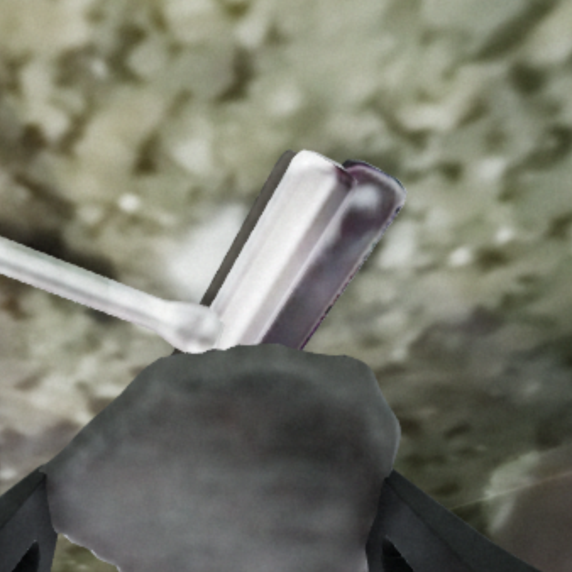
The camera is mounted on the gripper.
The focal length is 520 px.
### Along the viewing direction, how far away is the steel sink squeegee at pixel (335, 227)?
171 millimeters

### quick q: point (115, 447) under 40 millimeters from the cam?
No

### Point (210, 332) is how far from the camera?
176 millimeters

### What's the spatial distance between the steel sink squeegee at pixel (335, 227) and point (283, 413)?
93 millimeters

